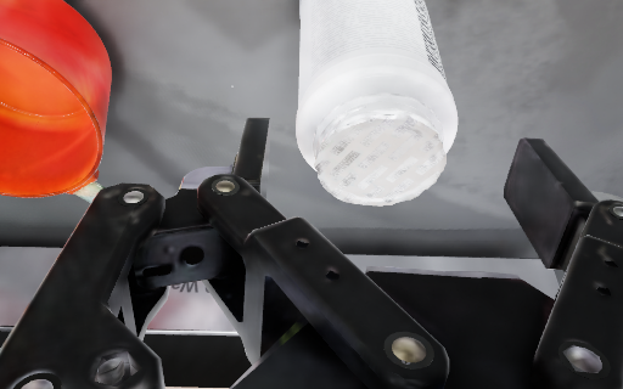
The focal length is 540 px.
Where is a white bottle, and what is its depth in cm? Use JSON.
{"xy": [351, 94], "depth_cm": 16.1}
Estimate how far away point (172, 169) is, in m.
0.318
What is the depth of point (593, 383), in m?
0.073
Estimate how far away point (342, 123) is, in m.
0.157
